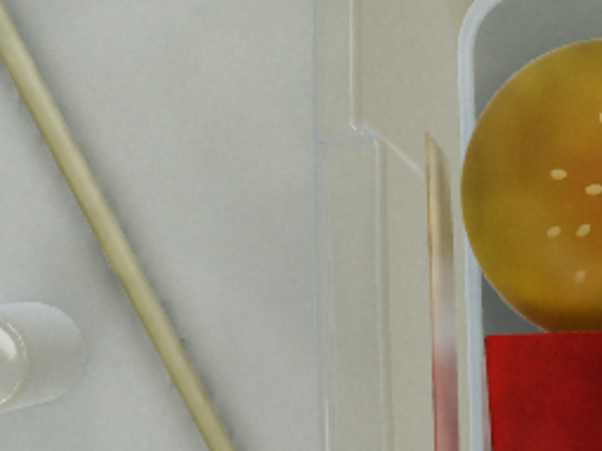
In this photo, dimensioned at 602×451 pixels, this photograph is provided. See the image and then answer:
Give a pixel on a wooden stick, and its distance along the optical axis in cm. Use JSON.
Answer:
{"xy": [67, 161], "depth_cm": 25.3}

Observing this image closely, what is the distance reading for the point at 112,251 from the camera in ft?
0.82

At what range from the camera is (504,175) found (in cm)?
22.8

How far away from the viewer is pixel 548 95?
8.99 inches

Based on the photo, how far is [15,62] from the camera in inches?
10.07

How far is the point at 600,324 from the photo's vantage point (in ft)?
0.74

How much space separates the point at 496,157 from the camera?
0.755 feet
